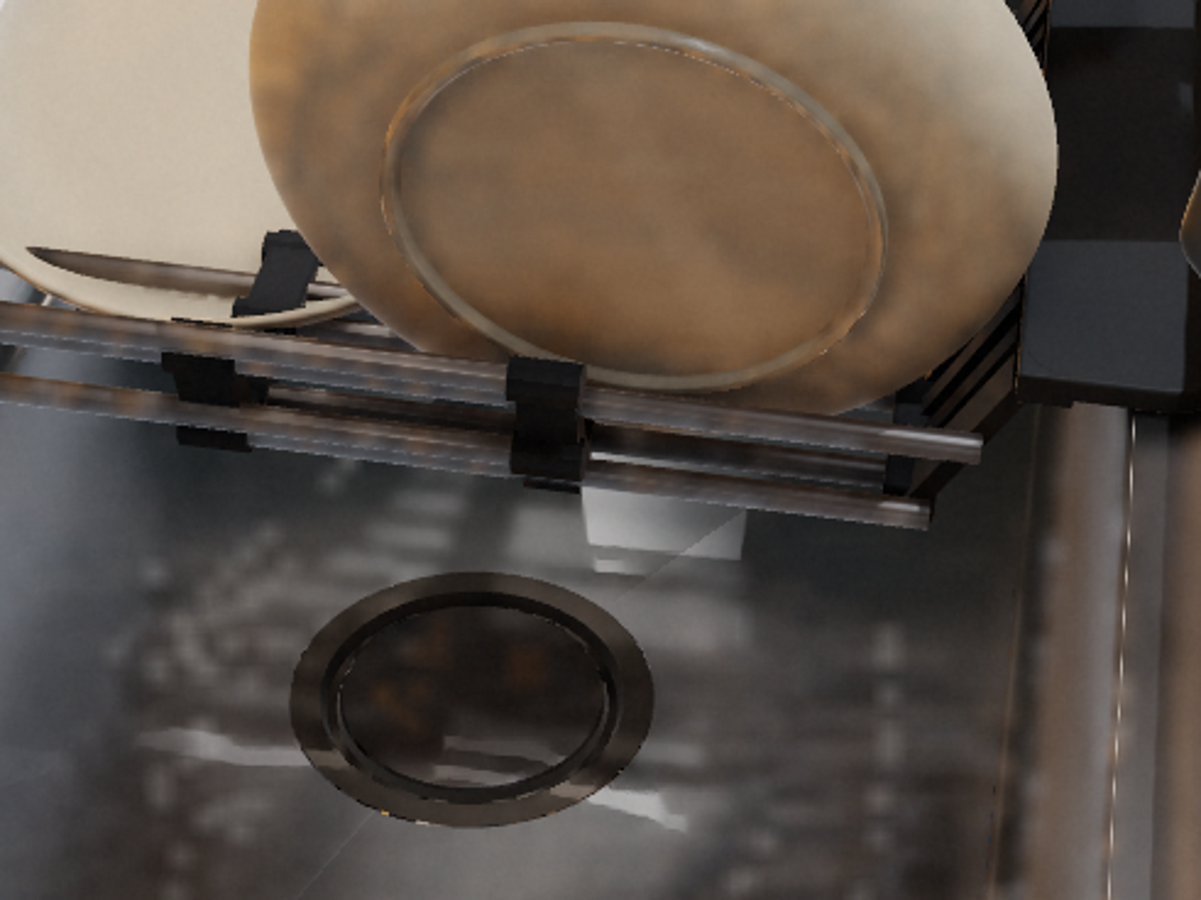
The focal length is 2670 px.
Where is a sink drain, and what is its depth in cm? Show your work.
Position in the image: (456, 705)
Edge pixels: (339, 699), (603, 699)
Apparent size = 603 - 339 = 264 px
Physical size ≈ 8.1 cm
Depth = focal length * physical size / apparent size = 2670 * 8.1 / 264 = 81.9 cm
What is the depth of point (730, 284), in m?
0.636
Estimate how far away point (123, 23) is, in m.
0.778
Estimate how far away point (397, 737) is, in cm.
80.9
